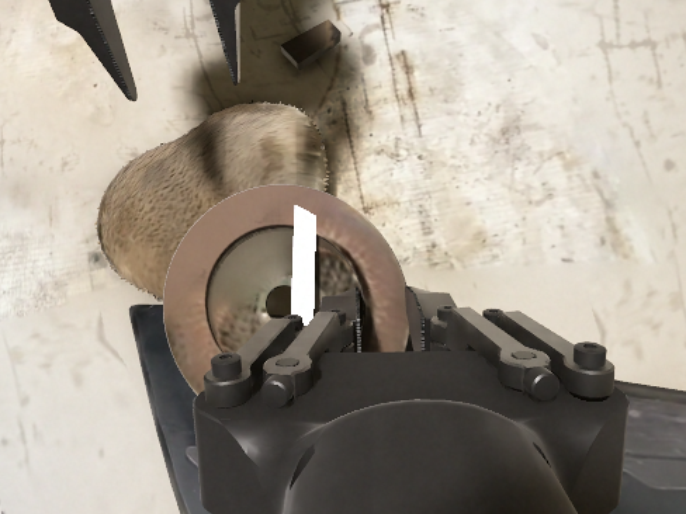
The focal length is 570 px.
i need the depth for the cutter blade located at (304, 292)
It's 22.7 cm away.
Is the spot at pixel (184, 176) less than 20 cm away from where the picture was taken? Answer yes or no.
no
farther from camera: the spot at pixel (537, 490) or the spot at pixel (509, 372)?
The spot at pixel (509, 372) is further away.
